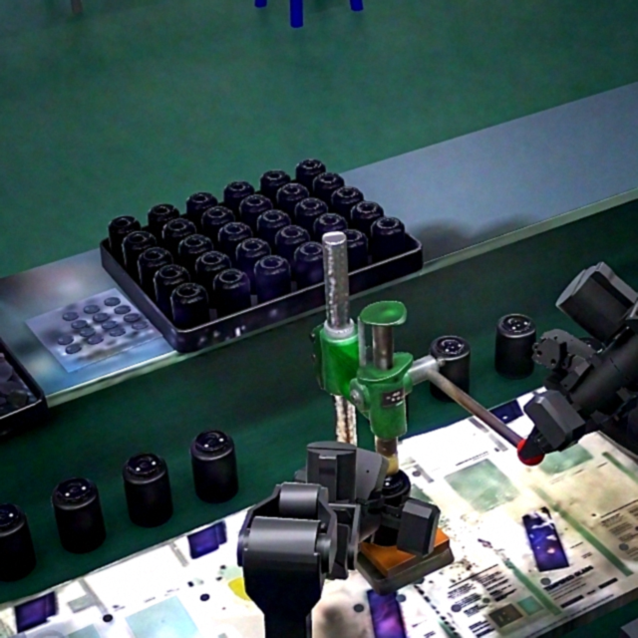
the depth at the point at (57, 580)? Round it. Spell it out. one hundred sixty-six centimetres
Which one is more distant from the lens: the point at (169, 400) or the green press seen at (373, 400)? the point at (169, 400)
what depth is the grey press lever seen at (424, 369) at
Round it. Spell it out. one hundred fifty-five centimetres
